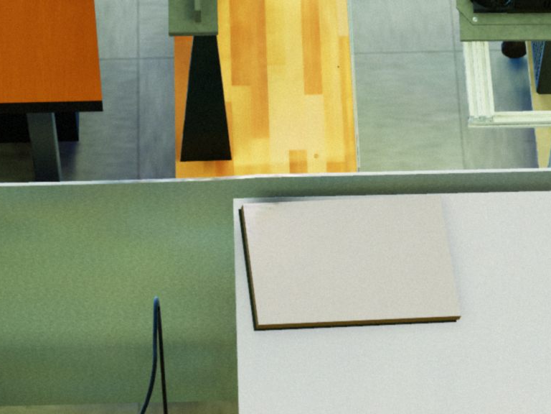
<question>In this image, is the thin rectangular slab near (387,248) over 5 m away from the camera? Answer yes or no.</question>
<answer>No.</answer>
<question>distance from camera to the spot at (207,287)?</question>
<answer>4.10 m.</answer>
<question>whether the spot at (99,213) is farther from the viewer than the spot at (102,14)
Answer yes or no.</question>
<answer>No.</answer>
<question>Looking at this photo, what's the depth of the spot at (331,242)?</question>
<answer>3.73 m.</answer>
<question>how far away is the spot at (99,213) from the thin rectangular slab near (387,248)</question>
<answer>0.48 m.</answer>
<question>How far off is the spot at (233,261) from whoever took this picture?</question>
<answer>4.05 m.</answer>
